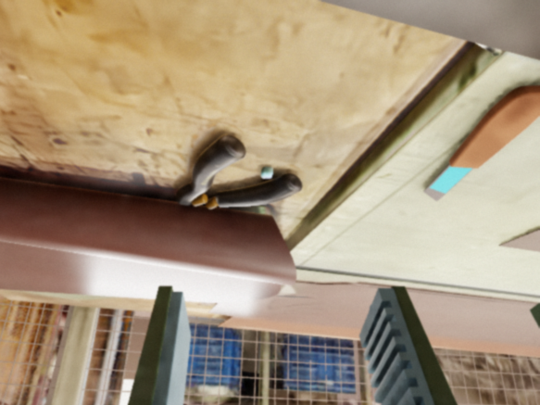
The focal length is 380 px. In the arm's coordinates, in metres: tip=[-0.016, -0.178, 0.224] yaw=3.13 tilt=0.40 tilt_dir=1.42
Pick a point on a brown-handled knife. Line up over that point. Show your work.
Brown-handled knife: pixel (508, 121)
Spot straight below the gripper: above the image
Offset right in the image ~ 0.152 m
Offset up in the image ~ -0.088 m
Image right, in the arm's axes = (cos(yaw), sin(yaw)) = (cos(3.13), sin(3.13)) = (-1.000, 0.012)
Image up, in the arm's axes = (-sin(yaw), cos(yaw)) = (-0.012, -1.000)
Move = offset right * image right + offset up * image up = 0.152 * (-1.000, 0.012) + (-0.088) * (-0.012, -1.000) = (-0.151, 0.090) m
New position = tip + move = (-0.016, -0.178) + (-0.151, 0.090) = (-0.167, -0.088) m
Distance to move = sqrt((-0.151)**2 + 0.090**2) = 0.176 m
Already lined up (within 0.02 m)? 0.176 >= 0.02, so no
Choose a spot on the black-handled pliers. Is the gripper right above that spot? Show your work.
Black-handled pliers: pixel (251, 195)
Spot straight below the gripper: above the image
Offset right in the image ~ -0.011 m
Offset up in the image ~ -0.231 m
Image right, in the arm's axes = (cos(yaw), sin(yaw)) = (cos(3.13), sin(3.13)) = (-1.000, 0.012)
Image up, in the arm's axes = (-sin(yaw), cos(yaw)) = (-0.012, -1.000)
Move = offset right * image right + offset up * image up = -0.011 * (-1.000, 0.012) + (-0.231) * (-0.012, -1.000) = (0.014, 0.231) m
New position = tip + move = (-0.016, -0.178) + (0.014, 0.231) = (-0.002, 0.053) m
Distance to move = sqrt(0.014**2 + 0.231**2) = 0.231 m
Lined up (within 0.02 m)? 0.231 >= 0.02, so no
